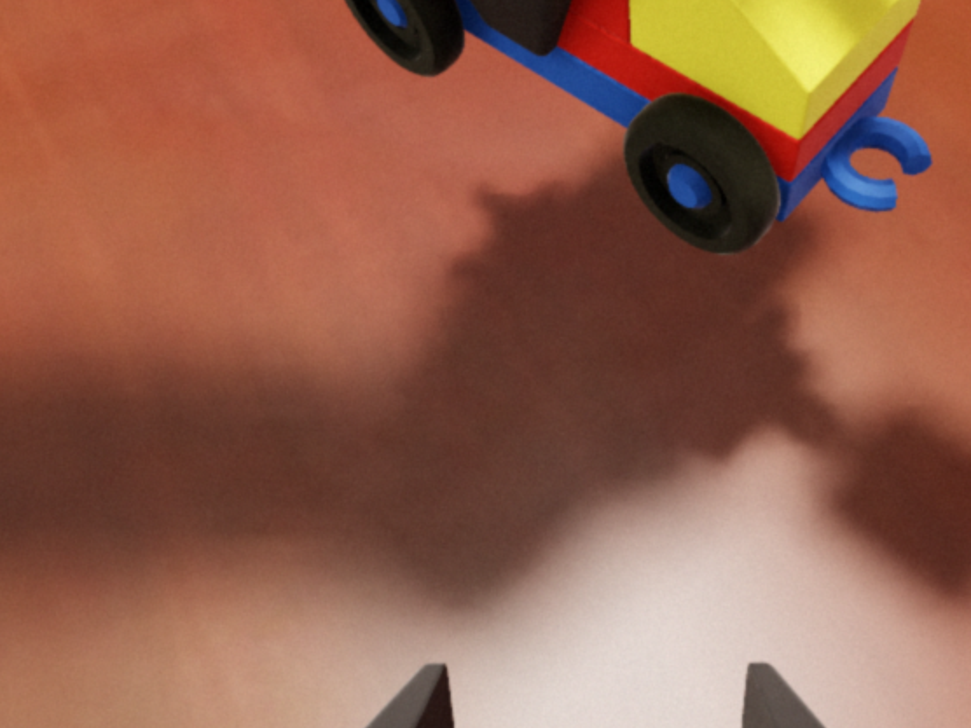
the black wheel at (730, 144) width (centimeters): 2.7
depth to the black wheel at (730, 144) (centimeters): 12.8
